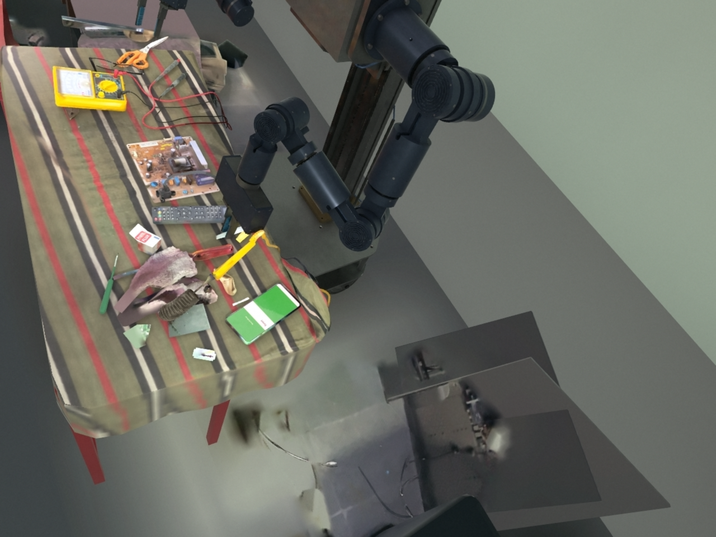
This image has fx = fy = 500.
the yellow soldering iron located at (244, 249) camera distance ... 101.3 centimeters
distance the yellow soldering iron located at (244, 249) to the grey remote control located at (173, 216) ... 23.8 centimeters
closest to lens, the yellow multimeter located at (84, 94) or the smartphone located at (253, 328) ... The smartphone
